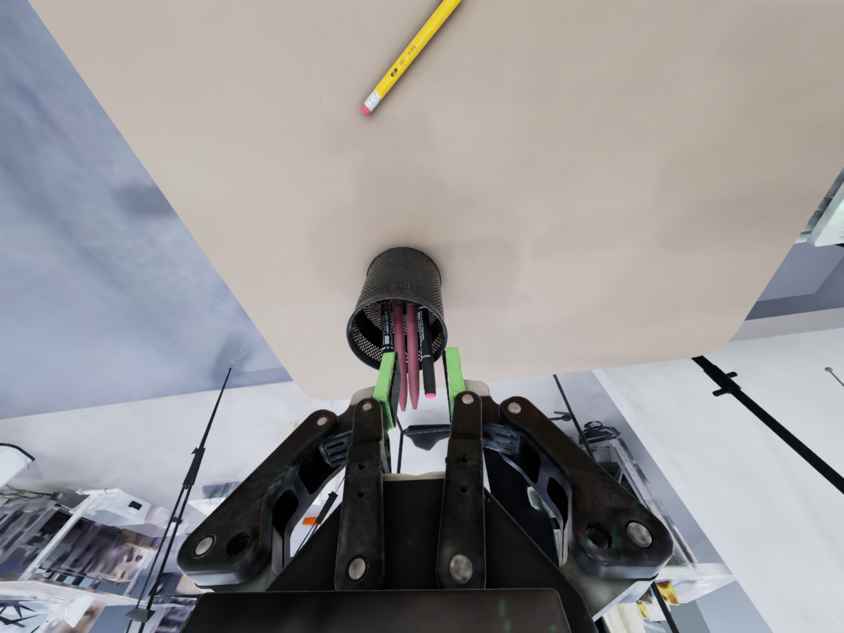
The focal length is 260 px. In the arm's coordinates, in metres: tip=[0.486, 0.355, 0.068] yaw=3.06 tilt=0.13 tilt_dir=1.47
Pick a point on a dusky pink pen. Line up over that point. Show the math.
Dusky pink pen: pixel (415, 394)
Where the gripper would land: (422, 262)
Error right in the image ≈ -0.011 m
Error up in the image ≈ -0.060 m
Image right, in the arm's axes = (cos(yaw), sin(yaw)) = (cos(3.06), sin(3.06)) = (-0.997, 0.082)
Image up, in the arm's axes = (-sin(yaw), cos(yaw)) = (-0.082, -0.997)
Move = error right × image right + error up × image up = -0.011 × (-0.997, 0.082) + (-0.060) × (-0.082, -0.997) = (0.016, 0.059) m
New position = tip + move = (0.486, 0.355) + (0.016, 0.059) = (0.502, 0.414) m
Length of the move = √(0.016² + 0.059²) = 0.061 m
Lined up already (within 0.02 m)? 0.061 ≥ 0.02, so no
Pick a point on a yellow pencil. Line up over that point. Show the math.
Yellow pencil: pixel (450, 4)
Where the gripper would land: (422, 262)
Error right in the image ≈ 0.037 m
Error up in the image ≈ 0.179 m
Image right, in the arm's axes = (cos(yaw), sin(yaw)) = (cos(3.06), sin(3.06)) = (-0.997, 0.082)
Image up, in the arm's axes = (-sin(yaw), cos(yaw)) = (-0.082, -0.997)
Move = error right × image right + error up × image up = 0.037 × (-0.997, 0.082) + 0.179 × (-0.082, -0.997) = (-0.052, -0.175) m
New position = tip + move = (0.486, 0.355) + (-0.052, -0.175) = (0.434, 0.180) m
Length of the move = √((-0.052)² + (-0.175)²) = 0.183 m
Lined up already (within 0.02 m)? 0.183 ≥ 0.02, so no
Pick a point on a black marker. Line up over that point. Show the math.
Black marker: pixel (428, 391)
Where the gripper would land: (422, 262)
Error right in the image ≈ 0.000 m
Error up in the image ≈ -0.052 m
Image right, in the arm's axes = (cos(yaw), sin(yaw)) = (cos(3.06), sin(3.06)) = (-0.997, 0.082)
Image up, in the arm's axes = (-sin(yaw), cos(yaw)) = (-0.082, -0.997)
Move = error right × image right + error up × image up = 0.000 × (-0.997, 0.082) + (-0.052) × (-0.082, -0.997) = (0.004, 0.052) m
New position = tip + move = (0.486, 0.355) + (0.004, 0.052) = (0.490, 0.407) m
Length of the move = √(0.004² + 0.052²) = 0.052 m
Lined up already (within 0.02 m)? 0.052 ≥ 0.02, so no
